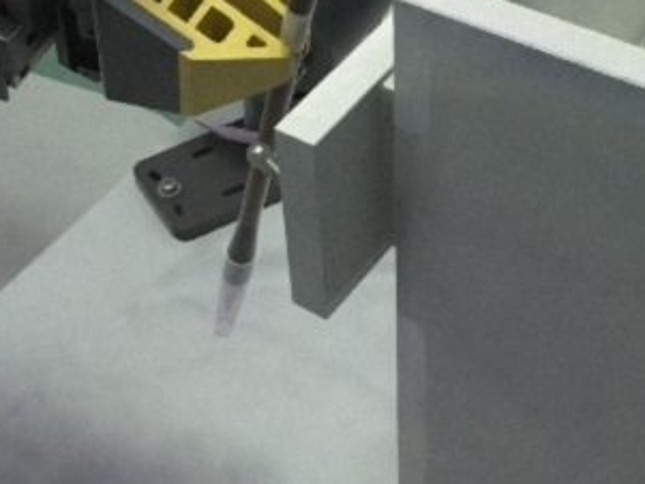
Prompt: How much greater is the camera distance to the point at (11,133) than to the point at (258,116)?
[A] 27 cm
[B] 52 cm
Response: B

Prompt: Quick one: depth of the point at (217,352)?
[A] 41 cm
[B] 76 cm
Response: B

Prompt: For the log: distance between the point at (28,180) and the point at (217,352)?
[A] 28 cm
[B] 57 cm
Response: B

Prompt: How far away does the point at (69,264) sit from the point where this was shot?
[A] 81 cm
[B] 52 cm
Response: A

Prompt: The point at (11,133) from the point at (69,264), distance?
[A] 56 cm
[B] 102 cm
Response: A

Prompt: depth check: the point at (637,172) beyond the point at (28,180)?
[A] Yes
[B] No
Response: B

Prompt: i need the depth for the point at (86,146)
[A] 205 cm
[B] 82 cm
[C] 325 cm
[D] 130 cm
Response: D

